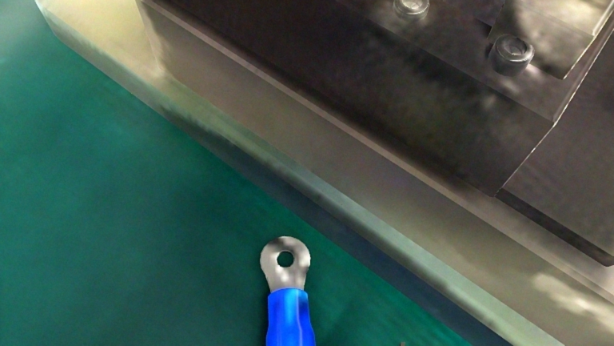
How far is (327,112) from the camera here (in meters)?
0.113

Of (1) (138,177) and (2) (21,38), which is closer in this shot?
(1) (138,177)

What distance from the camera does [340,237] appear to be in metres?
0.139

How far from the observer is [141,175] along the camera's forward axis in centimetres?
15.4

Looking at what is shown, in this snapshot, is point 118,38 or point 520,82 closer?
point 520,82

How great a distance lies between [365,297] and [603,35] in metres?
0.084

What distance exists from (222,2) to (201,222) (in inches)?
2.49

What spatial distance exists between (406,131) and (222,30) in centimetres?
5.1

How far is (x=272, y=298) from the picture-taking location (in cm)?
12.8

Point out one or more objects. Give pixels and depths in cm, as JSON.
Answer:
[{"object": "blue connector", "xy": [286, 326], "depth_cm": 12.2}]

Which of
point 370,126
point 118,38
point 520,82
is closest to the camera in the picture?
point 520,82

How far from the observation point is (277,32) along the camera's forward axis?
109mm

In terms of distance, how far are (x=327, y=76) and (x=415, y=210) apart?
3.7 cm

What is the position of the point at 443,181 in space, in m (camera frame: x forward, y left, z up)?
(0.105, -0.028, -0.002)

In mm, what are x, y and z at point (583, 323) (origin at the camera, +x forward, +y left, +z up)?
(107, -58, -32)

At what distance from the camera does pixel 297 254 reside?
141 millimetres

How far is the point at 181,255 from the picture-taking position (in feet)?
0.468

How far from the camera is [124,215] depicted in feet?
0.485
